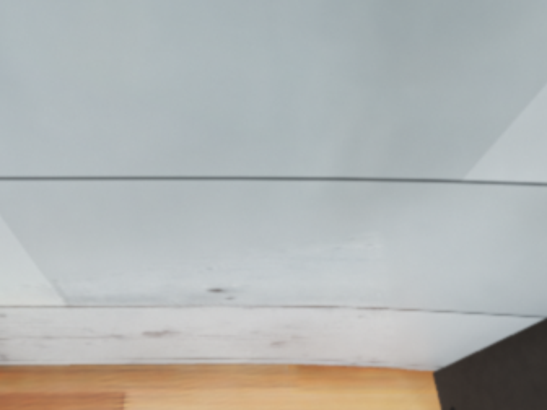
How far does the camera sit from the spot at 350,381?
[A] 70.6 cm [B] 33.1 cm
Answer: B
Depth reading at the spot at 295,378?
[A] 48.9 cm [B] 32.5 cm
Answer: B
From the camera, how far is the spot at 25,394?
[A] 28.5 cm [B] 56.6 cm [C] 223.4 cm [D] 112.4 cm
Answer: A
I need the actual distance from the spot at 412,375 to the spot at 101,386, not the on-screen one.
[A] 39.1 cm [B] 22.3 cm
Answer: B
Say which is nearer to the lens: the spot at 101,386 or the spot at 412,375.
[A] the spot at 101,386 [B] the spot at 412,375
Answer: A
